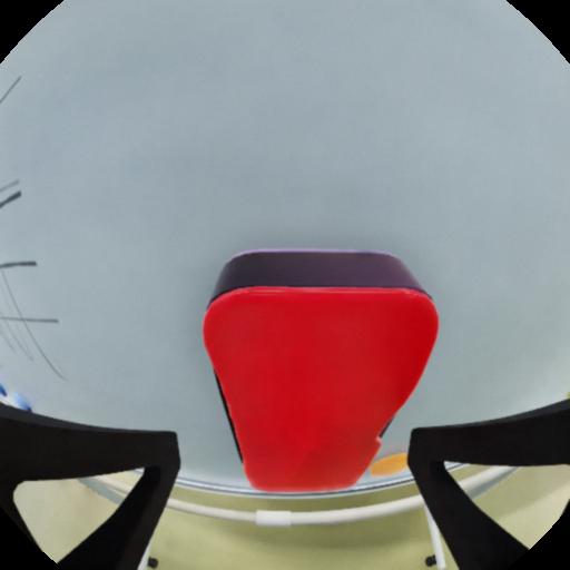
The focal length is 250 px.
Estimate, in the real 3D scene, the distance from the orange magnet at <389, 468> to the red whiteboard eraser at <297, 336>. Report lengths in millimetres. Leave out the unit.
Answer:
130
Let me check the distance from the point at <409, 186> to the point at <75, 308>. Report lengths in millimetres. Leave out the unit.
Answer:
114
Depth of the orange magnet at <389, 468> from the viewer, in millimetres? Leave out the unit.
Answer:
108
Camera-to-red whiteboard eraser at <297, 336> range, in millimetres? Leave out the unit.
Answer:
43
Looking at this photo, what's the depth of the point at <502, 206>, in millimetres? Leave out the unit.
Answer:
51
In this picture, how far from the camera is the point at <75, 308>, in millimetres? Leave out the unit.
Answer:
69
